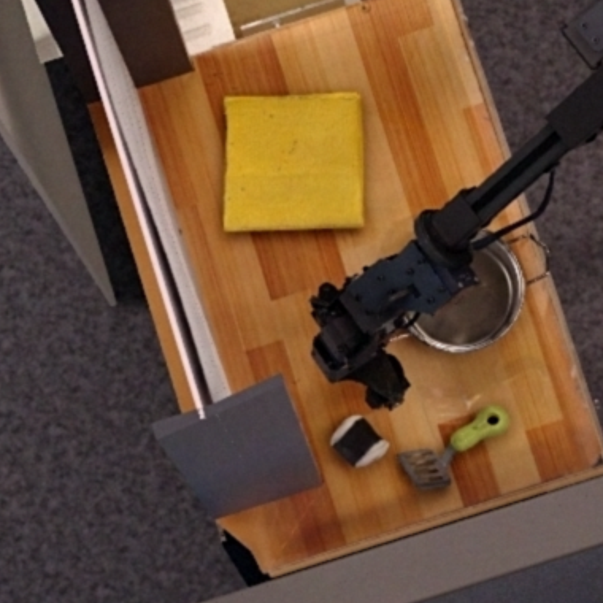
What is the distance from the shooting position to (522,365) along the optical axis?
7.554 ft

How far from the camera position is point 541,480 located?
228.6cm

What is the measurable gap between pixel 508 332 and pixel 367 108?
203mm

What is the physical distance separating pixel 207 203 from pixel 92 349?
62.1cm

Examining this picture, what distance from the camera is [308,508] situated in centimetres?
229.2

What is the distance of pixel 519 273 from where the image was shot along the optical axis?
228.7 cm

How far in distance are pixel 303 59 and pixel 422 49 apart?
0.091 metres

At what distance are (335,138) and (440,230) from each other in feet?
0.973

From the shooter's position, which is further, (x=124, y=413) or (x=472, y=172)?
(x=124, y=413)

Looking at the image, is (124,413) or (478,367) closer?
(478,367)

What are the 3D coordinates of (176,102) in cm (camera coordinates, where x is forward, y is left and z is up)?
(235.6, 9.5, 15.2)

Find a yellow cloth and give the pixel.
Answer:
[321, 186]

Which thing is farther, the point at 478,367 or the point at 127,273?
the point at 127,273

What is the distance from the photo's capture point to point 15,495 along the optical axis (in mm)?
2914

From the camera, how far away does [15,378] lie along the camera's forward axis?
2.935m

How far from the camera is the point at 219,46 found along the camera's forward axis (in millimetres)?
2362

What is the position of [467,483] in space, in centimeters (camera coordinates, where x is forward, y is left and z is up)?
(228.9, -12.3, -13.5)

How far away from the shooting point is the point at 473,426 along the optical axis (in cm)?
228.1
